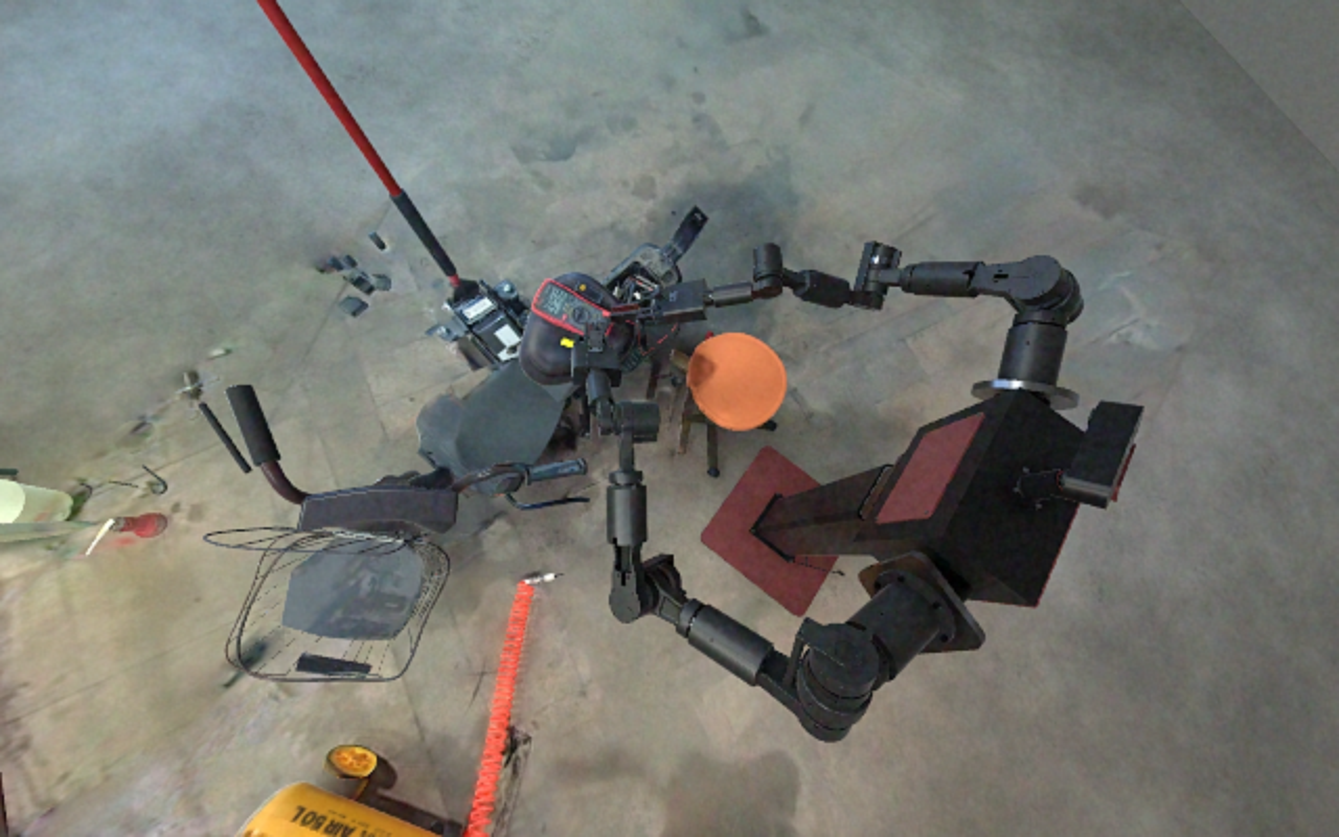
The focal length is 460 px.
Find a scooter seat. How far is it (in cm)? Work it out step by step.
Pixel: (553, 369)
Edges: (543, 384), (549, 322)
Span in the image = sqrt((549 - 543)**2 + (384 - 322)**2) = 62 px
Physical span ~ 15.0 cm
Distance = focal length * physical span / span in the image = 460 * 15.0 / 62 = 111.3 cm
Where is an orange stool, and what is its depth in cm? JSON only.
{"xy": [731, 369], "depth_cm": 142.3}
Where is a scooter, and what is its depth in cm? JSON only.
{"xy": [411, 490], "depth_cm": 75.3}
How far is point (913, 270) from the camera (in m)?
1.016
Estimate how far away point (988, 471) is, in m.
0.723
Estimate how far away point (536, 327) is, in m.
1.090
